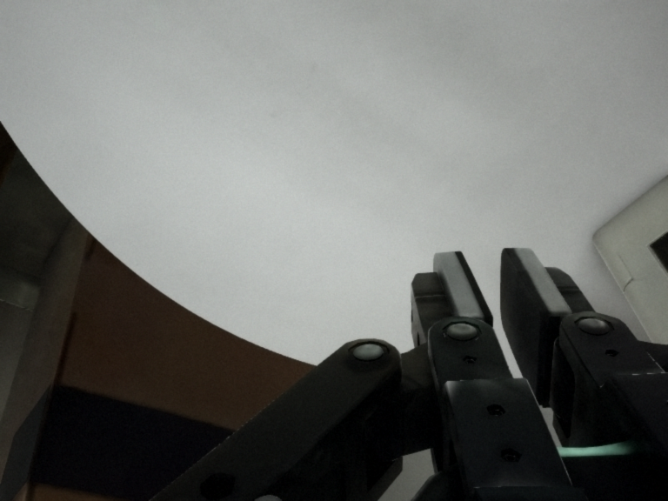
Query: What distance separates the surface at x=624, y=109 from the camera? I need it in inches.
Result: 19.6 in
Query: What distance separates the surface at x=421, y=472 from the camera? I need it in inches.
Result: 43.4 in
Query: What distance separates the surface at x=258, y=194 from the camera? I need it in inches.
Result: 20.3 in
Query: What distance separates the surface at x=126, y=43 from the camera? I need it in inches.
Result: 16.6 in
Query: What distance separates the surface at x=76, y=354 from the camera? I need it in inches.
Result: 39.5 in
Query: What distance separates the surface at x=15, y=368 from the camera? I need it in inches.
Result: 53.5 in
